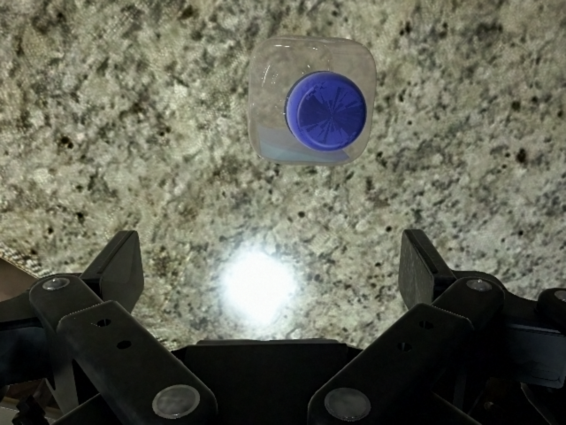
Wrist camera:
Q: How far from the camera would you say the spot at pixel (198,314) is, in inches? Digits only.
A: 16.1
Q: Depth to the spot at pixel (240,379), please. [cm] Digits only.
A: 8.4
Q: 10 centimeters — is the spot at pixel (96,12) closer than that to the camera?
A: no
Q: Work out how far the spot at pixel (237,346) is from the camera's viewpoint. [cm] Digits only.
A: 9.3
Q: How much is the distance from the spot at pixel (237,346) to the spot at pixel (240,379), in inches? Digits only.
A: 0.4
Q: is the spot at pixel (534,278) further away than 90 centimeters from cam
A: no
